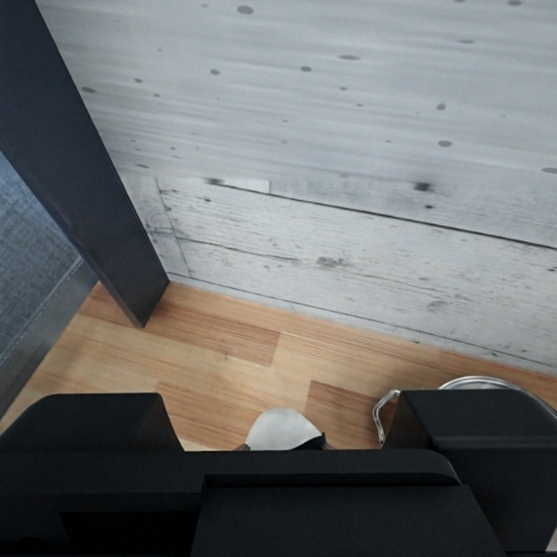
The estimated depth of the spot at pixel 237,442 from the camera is 8.2 inches.
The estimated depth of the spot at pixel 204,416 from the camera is 8.5 inches.
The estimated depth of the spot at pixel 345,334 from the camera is 9.9 inches.
